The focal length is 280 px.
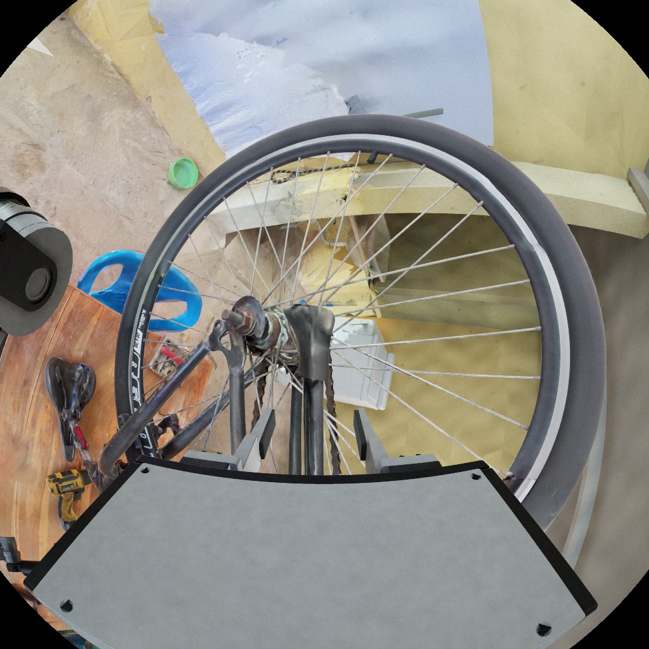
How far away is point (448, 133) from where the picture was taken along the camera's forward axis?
25.3cm

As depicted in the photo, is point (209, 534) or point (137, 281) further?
point (137, 281)

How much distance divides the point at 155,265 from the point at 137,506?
0.433m

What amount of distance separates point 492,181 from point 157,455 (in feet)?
1.785

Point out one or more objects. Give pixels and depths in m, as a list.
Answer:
- small green bowl (186, 168): 1.516 m
- yellow cordless drill (69, 491): 0.414 m

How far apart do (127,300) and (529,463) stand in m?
0.574

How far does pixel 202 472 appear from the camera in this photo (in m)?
0.094

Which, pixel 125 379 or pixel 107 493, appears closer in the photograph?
pixel 107 493

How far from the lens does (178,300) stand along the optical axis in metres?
0.844

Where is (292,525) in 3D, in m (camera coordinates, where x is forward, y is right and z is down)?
(0.071, -0.010, 0.062)

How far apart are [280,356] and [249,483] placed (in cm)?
22.8

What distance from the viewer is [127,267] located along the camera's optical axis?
0.634 m

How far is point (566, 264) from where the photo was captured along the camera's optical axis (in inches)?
7.23

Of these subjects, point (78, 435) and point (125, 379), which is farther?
point (78, 435)

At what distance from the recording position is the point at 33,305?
121 millimetres

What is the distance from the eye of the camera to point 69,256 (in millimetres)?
150

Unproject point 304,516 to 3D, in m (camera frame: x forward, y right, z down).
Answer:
(0.076, -0.006, 0.062)

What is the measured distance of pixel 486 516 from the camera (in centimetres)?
6.6
